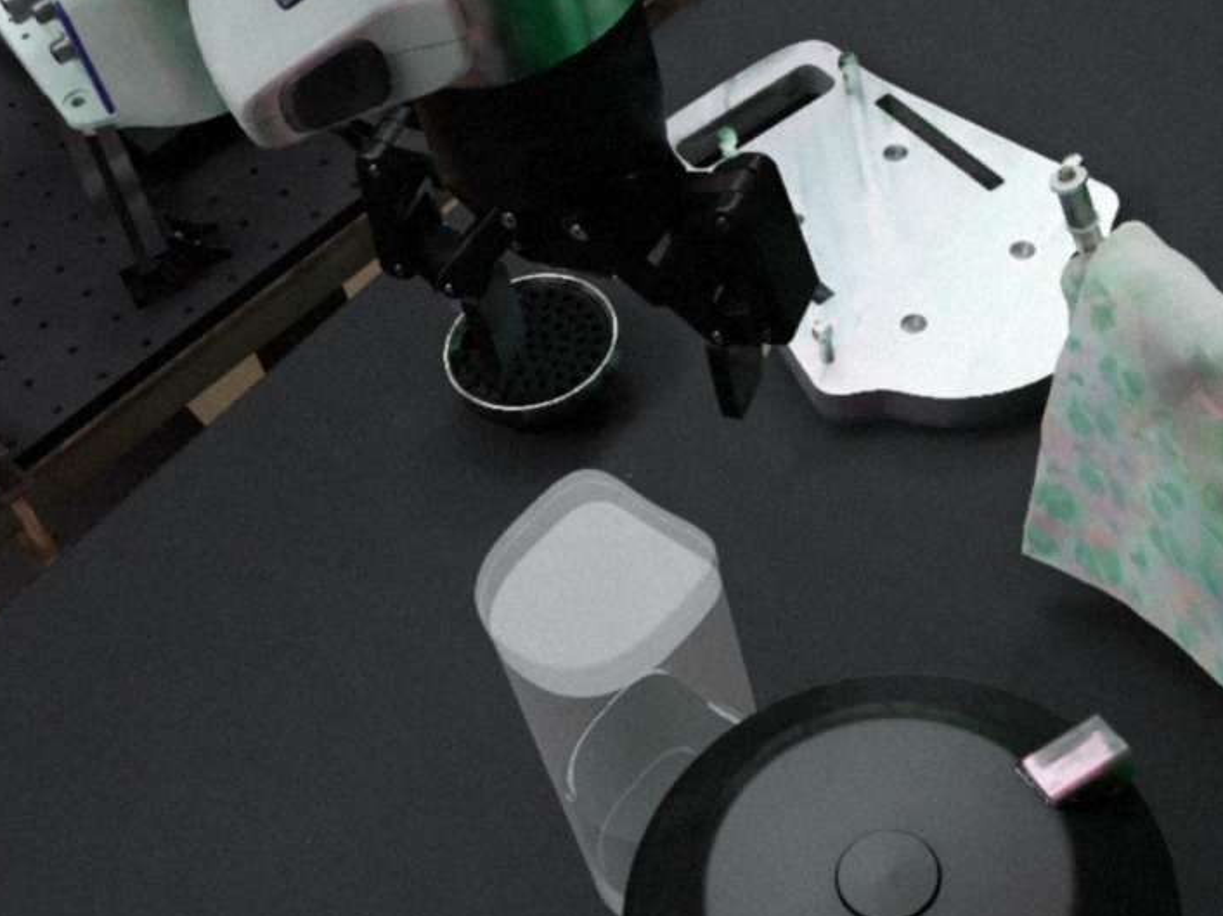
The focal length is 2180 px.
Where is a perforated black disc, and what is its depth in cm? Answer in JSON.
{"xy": [603, 321], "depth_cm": 109.7}
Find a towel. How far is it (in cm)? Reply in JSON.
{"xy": [1125, 404], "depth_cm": 87.8}
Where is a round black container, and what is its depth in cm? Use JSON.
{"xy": [543, 418], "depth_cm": 107.2}
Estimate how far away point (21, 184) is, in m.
1.293
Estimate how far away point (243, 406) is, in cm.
115.5
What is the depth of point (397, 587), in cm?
105.8
